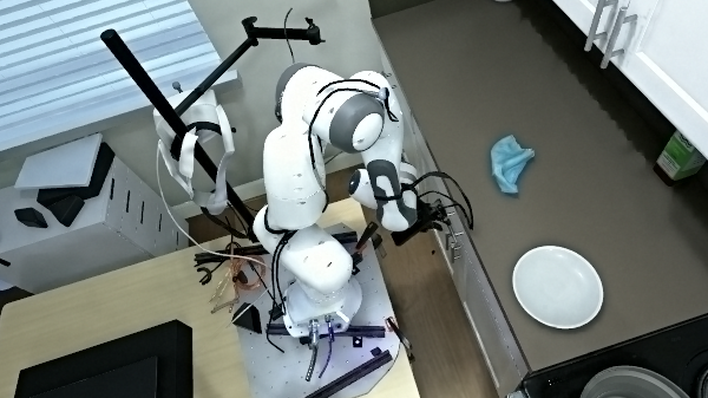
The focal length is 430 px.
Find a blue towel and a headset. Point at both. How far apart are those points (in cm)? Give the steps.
Blue towel: pixel (504, 155), depth ≈ 126.8 cm
Headset: pixel (211, 112), depth ≈ 104.4 cm
Difference in the image plane ≈ 78.9 cm
Depth difference = 126.8 - 104.4 = 22.4 cm
Distance = sqrt(difference in the image plane^2 + depth difference^2) = sqrt(78.9^2 + 22.4^2) = 82.0 cm
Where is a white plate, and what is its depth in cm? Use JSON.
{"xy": [552, 282], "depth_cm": 104.8}
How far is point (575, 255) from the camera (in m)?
1.057
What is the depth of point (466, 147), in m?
1.333
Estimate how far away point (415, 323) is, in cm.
193.8
